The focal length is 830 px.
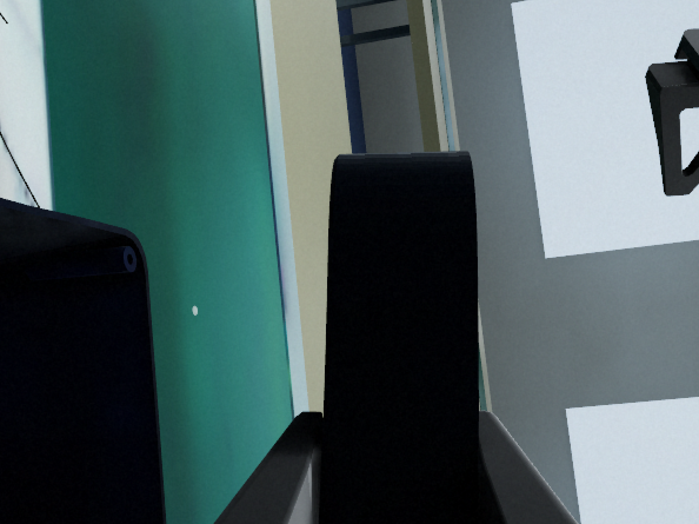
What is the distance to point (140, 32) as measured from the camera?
0.547m

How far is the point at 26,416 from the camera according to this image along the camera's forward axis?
314mm

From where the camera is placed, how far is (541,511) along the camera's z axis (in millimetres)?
79

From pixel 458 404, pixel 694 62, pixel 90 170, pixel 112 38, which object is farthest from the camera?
pixel 112 38

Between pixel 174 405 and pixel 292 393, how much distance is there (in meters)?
0.257

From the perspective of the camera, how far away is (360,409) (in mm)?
96

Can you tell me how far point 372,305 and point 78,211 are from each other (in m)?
0.377

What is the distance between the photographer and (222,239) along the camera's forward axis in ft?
2.146

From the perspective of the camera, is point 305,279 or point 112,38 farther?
point 305,279

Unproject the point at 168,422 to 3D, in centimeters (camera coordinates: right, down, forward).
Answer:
(-11.3, 10.0, 52.1)

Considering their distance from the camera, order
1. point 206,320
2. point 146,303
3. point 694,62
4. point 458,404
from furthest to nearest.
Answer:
point 206,320
point 694,62
point 146,303
point 458,404

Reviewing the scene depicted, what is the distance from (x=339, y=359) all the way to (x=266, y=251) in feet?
2.200

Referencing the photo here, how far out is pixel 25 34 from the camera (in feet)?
1.334

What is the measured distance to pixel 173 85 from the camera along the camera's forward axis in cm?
59.2

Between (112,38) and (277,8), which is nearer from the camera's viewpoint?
(112,38)

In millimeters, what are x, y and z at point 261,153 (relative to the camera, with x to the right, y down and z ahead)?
(-83, -103, 785)

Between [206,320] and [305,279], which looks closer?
[206,320]

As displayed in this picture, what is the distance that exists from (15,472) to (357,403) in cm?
25.7

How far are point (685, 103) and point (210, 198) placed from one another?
360mm

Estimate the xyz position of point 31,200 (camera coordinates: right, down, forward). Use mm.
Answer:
(-152, -29, 396)

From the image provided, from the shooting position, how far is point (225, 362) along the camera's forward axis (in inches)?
24.73

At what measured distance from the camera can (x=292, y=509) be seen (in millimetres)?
81
